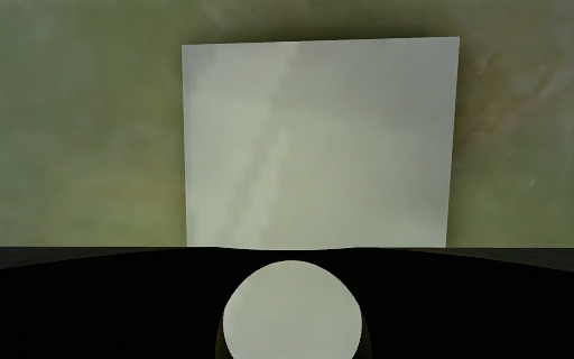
Are the camera and the point at (295,332) separated by more than 11 in? Format: JSON

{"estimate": false}

How much distance separates the camera from the point at (130,65)? In inches, please. Format: JSON

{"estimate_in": 5.2}

How far apart, point to point, are the point at (130,65) and the point at (185,152)? In inches, please. Format: JSON

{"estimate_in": 1.3}

